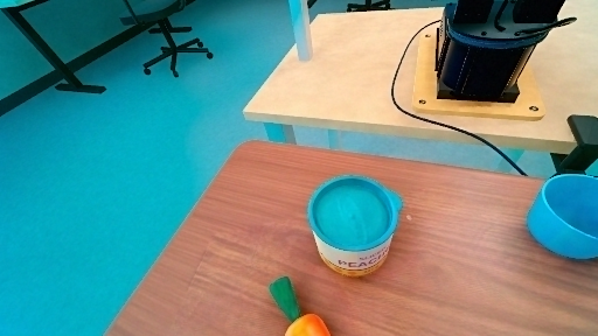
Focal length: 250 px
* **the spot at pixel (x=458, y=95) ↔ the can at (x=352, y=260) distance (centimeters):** 26.6
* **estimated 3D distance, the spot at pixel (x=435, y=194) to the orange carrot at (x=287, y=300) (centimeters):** 16.8
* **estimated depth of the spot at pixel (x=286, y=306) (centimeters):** 17.7
